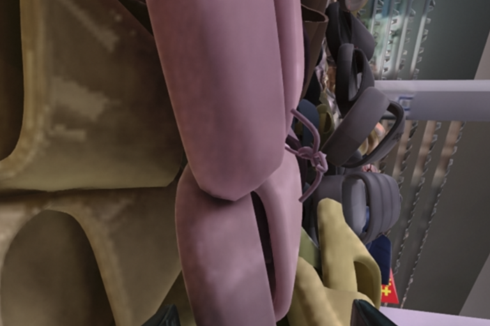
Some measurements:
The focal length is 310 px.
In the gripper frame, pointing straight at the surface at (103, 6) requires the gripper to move up.
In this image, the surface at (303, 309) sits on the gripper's right.
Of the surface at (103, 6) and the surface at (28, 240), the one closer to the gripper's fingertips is the surface at (28, 240).
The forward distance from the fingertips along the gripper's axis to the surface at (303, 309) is 0.105 m.
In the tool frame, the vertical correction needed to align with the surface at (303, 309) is 0.097 m down.
